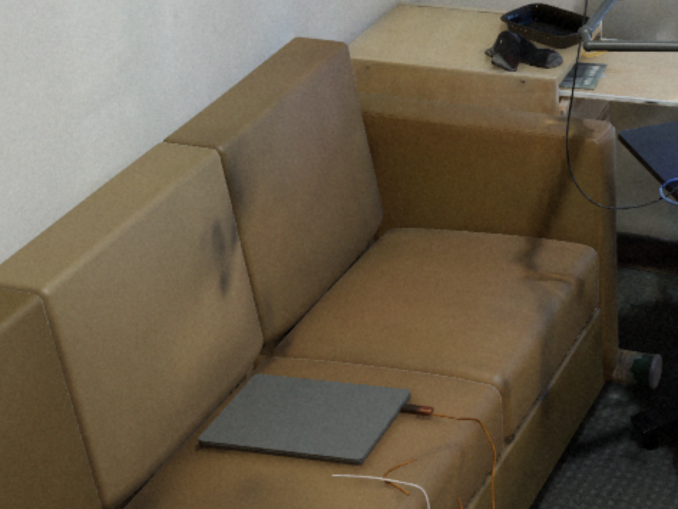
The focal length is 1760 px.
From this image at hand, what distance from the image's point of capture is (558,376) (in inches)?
147.34

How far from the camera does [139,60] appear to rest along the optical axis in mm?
3439

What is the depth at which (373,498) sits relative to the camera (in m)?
3.12

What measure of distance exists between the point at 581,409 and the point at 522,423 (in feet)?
1.24

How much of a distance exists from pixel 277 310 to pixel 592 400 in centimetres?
80.5

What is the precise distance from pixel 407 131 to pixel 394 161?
0.295ft

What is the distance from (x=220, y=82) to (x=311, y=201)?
318 millimetres

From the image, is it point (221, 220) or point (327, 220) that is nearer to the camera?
point (221, 220)

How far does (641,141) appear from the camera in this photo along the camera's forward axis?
3.65 metres

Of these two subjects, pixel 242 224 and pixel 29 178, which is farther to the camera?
pixel 242 224

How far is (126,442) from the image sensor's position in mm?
3220

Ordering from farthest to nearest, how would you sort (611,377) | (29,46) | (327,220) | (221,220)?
1. (611,377)
2. (327,220)
3. (221,220)
4. (29,46)

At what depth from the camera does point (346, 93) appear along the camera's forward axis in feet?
12.84

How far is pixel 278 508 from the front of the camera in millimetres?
3125

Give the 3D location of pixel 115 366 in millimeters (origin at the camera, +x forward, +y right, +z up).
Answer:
(3177, -394, -197)

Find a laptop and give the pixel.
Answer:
[263,403]

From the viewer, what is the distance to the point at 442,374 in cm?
349.7

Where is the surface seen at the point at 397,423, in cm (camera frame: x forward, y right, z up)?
(330.7, 11.0, -31.5)
